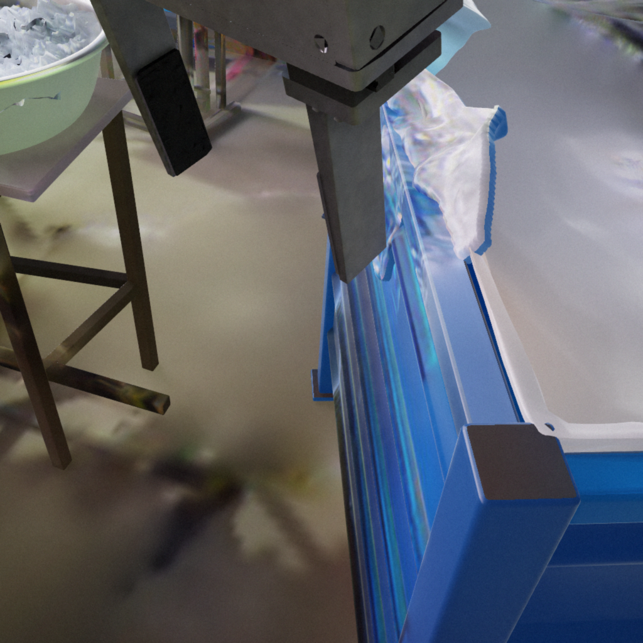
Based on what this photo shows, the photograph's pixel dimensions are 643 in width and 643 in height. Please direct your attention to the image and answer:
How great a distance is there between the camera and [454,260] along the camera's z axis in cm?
52.1

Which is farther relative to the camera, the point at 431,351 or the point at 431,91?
the point at 431,91

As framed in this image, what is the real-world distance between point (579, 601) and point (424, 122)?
0.412m

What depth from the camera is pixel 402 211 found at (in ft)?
1.961

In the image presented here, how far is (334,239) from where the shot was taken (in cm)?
25.4

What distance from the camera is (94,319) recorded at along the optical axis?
118.9 centimetres

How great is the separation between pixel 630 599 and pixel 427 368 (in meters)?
0.201

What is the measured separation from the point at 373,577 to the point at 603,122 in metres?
0.621

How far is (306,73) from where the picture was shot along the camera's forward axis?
7.35 inches

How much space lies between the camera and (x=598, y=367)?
581 mm

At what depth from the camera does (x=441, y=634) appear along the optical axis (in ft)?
1.510

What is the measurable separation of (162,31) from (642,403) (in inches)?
17.64

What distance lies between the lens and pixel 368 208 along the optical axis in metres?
0.253

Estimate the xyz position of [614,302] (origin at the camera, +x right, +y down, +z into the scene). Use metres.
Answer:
(0.262, -0.017, 0.646)

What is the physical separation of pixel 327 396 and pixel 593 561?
969 mm

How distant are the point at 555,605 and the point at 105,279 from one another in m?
0.990

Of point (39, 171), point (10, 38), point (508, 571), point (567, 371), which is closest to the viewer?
point (508, 571)

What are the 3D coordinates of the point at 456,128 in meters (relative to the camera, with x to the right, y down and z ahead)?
(0.118, -0.169, 0.632)

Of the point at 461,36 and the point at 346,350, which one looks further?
the point at 346,350

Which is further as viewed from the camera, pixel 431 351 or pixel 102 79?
pixel 102 79

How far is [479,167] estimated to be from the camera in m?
0.553

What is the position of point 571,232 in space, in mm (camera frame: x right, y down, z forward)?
(249, -89, 720)

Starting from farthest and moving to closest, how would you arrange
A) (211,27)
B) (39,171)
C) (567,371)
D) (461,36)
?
(39,171) → (461,36) → (567,371) → (211,27)
